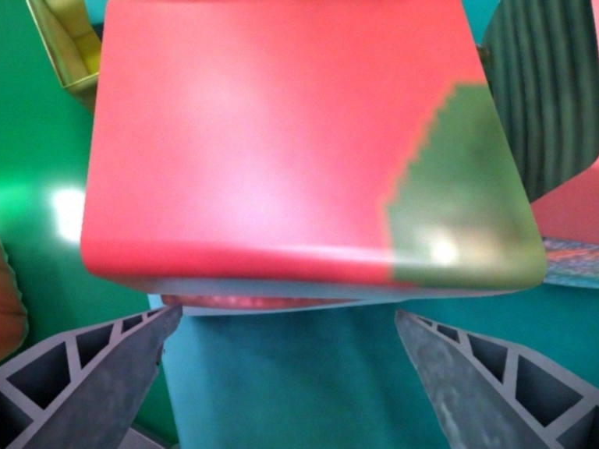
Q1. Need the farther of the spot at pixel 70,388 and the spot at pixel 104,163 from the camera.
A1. the spot at pixel 104,163

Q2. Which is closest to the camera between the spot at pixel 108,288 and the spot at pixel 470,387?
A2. the spot at pixel 470,387

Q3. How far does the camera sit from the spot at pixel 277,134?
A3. ~4.3 inches

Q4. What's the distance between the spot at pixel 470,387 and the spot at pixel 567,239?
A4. ~4.9 inches

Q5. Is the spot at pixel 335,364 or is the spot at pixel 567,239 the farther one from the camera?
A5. the spot at pixel 335,364

